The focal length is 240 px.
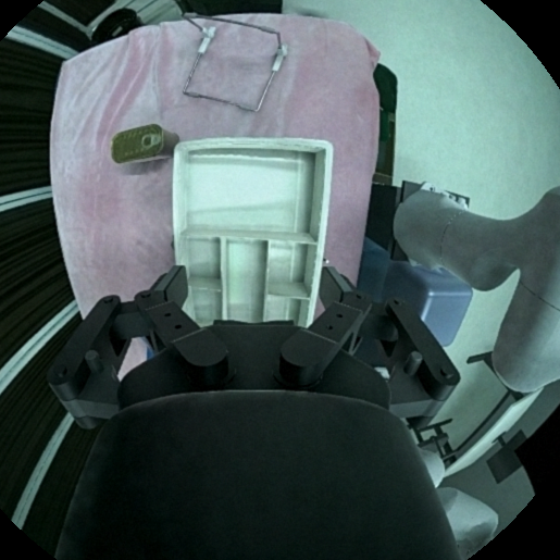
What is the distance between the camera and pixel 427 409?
0.210 feet

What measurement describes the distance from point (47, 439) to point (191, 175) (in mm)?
1409

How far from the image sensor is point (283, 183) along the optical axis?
0.727 feet

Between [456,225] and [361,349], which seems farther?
[361,349]

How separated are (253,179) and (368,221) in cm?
44.3

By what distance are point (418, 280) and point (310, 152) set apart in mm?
484

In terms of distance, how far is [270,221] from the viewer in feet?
0.777

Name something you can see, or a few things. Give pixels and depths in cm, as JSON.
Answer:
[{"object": "black case", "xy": [265, 5], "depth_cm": 59.8}, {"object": "grey metal rod stand", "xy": [275, 67], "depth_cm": 31.0}, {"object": "meat can", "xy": [139, 140], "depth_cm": 28.6}, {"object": "black stool", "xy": [188, 11], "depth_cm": 58.0}]

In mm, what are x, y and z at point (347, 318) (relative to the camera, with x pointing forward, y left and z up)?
(84, -24, -14)

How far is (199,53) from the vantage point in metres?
0.285

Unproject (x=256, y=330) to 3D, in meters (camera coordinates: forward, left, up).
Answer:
(0.085, 0.008, -0.018)

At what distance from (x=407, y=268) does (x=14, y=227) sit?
4.146 feet

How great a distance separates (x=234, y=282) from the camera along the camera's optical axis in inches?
10.32

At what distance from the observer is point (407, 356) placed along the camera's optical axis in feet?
0.270

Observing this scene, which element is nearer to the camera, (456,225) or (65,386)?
(65,386)

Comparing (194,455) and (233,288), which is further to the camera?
(233,288)

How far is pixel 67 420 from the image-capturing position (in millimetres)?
772

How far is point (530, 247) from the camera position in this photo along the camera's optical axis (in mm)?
161
